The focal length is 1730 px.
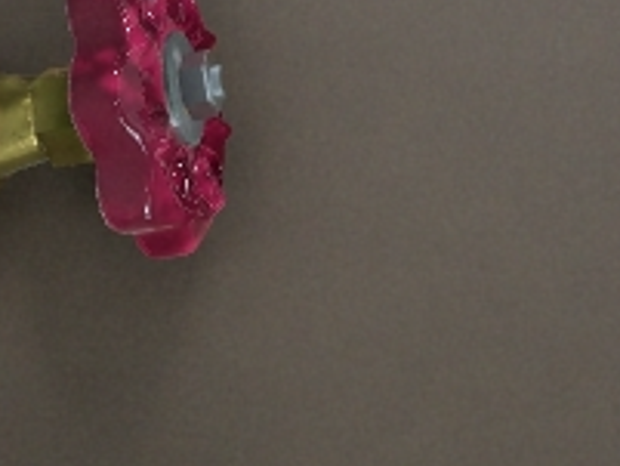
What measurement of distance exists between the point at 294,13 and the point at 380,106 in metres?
0.023

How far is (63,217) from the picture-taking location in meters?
0.306

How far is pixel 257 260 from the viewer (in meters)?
0.306

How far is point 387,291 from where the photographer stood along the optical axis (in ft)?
1.004

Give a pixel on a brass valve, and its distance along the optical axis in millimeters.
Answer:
(158, 174), 262 millimeters

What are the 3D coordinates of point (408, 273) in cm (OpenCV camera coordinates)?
(1.7, 0.7, 30.7)

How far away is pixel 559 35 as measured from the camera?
12.36 inches

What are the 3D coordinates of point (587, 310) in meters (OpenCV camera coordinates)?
(0.049, 0.014, 0.307)

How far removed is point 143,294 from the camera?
30.5 cm

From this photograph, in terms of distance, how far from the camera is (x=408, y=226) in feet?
1.010

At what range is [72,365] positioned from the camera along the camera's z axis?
302 mm

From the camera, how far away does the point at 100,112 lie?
10.04 inches
